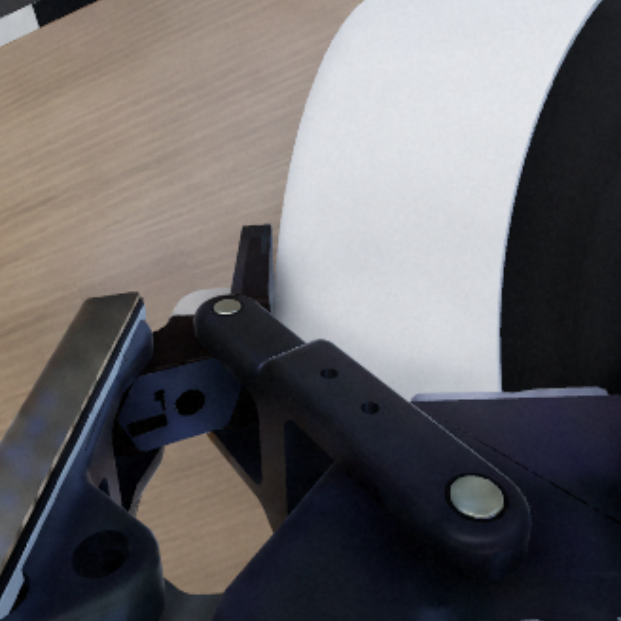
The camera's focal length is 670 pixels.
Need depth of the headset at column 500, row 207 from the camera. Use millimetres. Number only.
126
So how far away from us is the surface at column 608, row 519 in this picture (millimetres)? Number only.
83
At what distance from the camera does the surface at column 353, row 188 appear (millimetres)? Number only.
136
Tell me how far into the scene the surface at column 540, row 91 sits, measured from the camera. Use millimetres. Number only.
125
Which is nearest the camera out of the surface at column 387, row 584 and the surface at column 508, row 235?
surface at column 387, row 584
